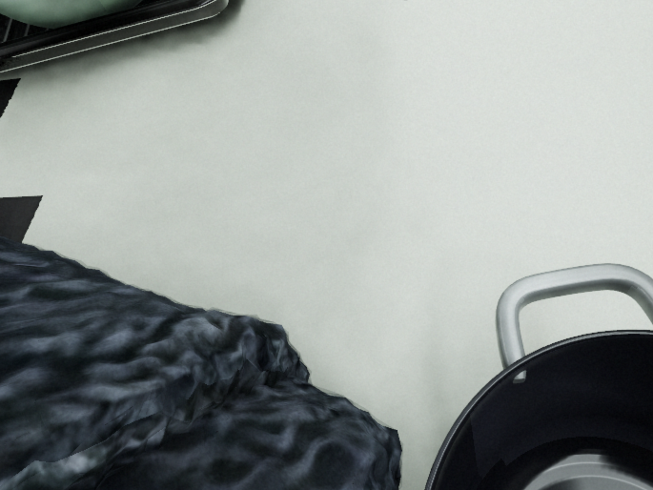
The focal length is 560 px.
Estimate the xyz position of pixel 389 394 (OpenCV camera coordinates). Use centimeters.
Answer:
(2.5, 5.9, 23.7)

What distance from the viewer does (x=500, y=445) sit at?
20.5cm

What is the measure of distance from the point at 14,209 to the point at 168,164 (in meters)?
0.093

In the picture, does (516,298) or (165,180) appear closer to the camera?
(516,298)

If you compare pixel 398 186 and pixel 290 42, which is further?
pixel 290 42

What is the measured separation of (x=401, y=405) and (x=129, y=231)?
6.55 inches

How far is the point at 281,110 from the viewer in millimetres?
324

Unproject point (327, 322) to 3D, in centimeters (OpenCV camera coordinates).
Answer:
(0.0, 3.3, 25.6)

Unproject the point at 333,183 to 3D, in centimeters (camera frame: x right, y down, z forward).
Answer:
(0.3, -3.3, 29.1)

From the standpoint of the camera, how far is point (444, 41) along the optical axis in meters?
0.328

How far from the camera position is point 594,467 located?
0.210 metres

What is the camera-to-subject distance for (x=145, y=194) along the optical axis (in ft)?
1.017

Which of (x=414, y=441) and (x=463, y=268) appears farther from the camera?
(x=463, y=268)

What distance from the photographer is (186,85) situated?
0.349 metres

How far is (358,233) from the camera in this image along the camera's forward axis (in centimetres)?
27.4

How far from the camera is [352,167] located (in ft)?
0.965

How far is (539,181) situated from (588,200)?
0.077 ft

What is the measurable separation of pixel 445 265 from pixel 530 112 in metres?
0.102

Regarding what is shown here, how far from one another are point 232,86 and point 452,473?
0.845ft

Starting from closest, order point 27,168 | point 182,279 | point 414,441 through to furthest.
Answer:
point 414,441 < point 182,279 < point 27,168

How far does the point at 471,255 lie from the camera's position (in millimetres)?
259

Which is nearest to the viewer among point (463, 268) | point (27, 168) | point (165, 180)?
point (463, 268)

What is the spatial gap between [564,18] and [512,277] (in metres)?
0.176
